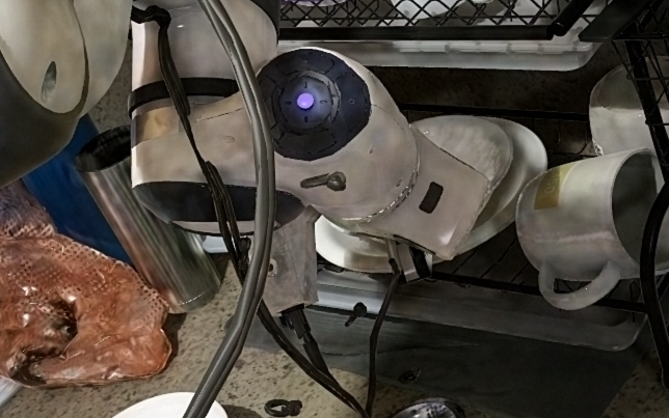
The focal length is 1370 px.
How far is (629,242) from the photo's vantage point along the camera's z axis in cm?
109.8

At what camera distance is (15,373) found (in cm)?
132.8

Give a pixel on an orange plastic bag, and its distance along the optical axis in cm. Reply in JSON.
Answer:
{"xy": [98, 323], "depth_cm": 134.8}

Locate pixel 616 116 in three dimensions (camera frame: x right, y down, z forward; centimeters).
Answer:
(22.5, -7.4, 109.7)

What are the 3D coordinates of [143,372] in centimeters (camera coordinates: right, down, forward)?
(-18.2, 15.7, 131.3)

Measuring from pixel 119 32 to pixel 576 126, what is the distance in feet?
2.39

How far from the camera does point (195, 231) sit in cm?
90.5

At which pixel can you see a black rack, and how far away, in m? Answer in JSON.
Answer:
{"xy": [489, 275], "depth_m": 1.199}

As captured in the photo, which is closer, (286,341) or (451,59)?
(286,341)

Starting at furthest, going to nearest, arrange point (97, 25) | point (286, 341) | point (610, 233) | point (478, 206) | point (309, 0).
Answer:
point (309, 0), point (610, 233), point (478, 206), point (286, 341), point (97, 25)

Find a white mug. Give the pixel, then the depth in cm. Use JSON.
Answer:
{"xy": [582, 199], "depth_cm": 102.4}

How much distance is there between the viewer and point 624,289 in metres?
1.12

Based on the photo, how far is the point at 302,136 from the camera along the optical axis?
79.9 cm

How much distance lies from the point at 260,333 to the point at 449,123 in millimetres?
268

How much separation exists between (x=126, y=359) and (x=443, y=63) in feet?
1.53

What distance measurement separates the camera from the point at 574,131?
4.407 feet

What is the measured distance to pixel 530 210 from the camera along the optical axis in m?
1.06

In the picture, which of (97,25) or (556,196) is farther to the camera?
(556,196)

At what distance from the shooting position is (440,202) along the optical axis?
0.92 metres

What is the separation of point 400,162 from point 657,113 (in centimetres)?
22.0
